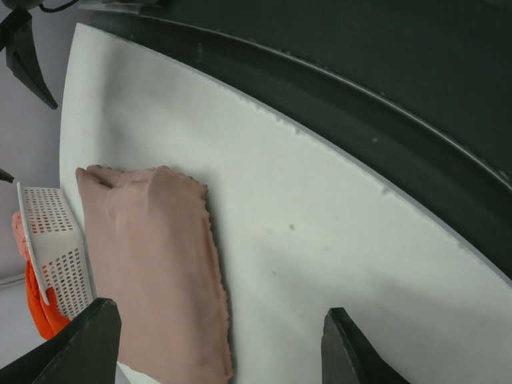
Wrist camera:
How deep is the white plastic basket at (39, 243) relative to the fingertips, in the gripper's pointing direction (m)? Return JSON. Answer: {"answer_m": 0.22}
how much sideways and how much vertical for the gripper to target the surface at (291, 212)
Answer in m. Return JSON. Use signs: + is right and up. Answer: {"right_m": 0.03, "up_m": 0.03}
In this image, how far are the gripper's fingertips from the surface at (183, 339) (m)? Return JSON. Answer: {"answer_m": 0.08}
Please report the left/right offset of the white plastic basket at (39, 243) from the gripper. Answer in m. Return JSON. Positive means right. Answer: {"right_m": -0.33}
